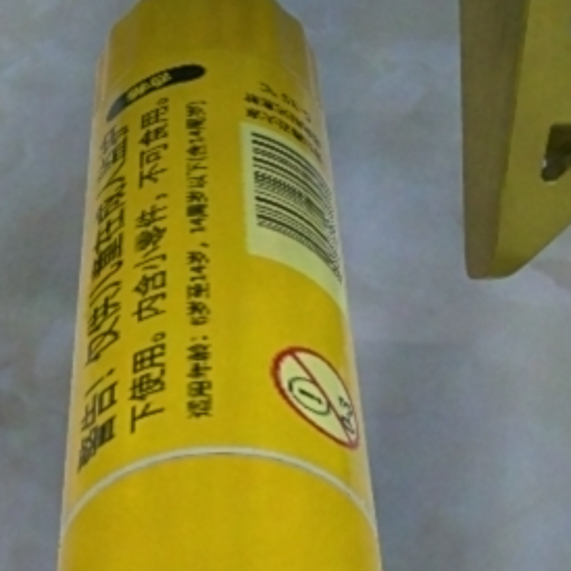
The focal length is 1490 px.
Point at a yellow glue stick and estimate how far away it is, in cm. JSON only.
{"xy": [228, 274], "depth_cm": 12.4}
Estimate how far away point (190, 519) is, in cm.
10.5
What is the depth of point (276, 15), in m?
0.160
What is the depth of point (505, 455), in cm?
30.0
